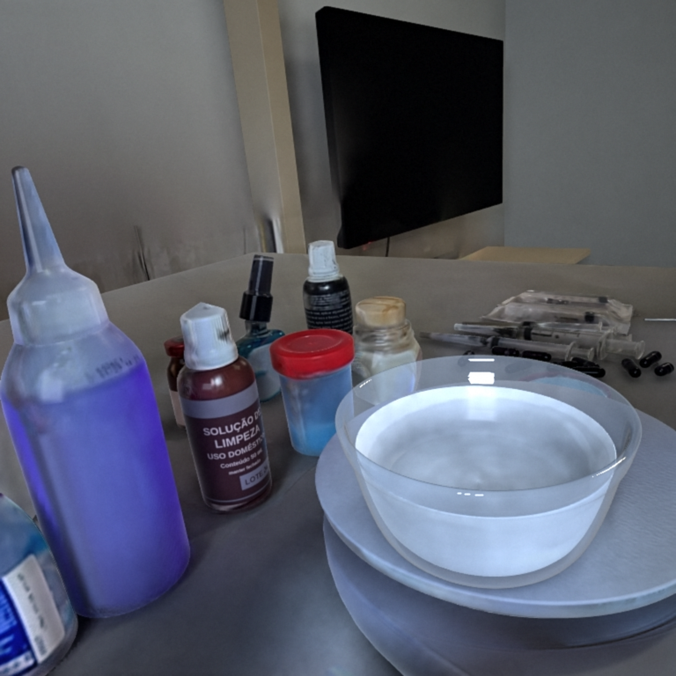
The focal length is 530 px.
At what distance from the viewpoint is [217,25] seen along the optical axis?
44.09 inches

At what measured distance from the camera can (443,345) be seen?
0.419m

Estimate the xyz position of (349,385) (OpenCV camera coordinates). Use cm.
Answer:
(0.6, 2.5, 27.8)

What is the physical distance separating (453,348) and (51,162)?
0.814 meters

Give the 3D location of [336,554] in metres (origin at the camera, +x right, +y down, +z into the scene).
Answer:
(0.000, 0.073, 0.179)

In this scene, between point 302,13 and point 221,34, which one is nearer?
point 221,34

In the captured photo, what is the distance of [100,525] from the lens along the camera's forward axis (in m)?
0.179

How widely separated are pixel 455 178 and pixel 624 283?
4.158 ft

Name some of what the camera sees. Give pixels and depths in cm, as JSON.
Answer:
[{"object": "purple liquid bottle", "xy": [107, 411], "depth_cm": 17.2}, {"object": "brown bottle", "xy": [212, 407], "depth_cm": 22.4}, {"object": "clear glass bowl", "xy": [530, 459], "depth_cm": 17.0}]

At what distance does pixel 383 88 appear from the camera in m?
1.371

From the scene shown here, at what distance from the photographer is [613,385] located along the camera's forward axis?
0.325 meters

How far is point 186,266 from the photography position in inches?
44.70

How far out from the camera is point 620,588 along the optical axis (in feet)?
0.446

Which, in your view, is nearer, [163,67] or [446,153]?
[163,67]

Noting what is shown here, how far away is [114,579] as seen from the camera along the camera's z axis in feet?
0.612

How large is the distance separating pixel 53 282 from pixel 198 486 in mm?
136

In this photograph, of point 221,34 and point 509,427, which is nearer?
point 509,427

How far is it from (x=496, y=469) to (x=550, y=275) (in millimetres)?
478
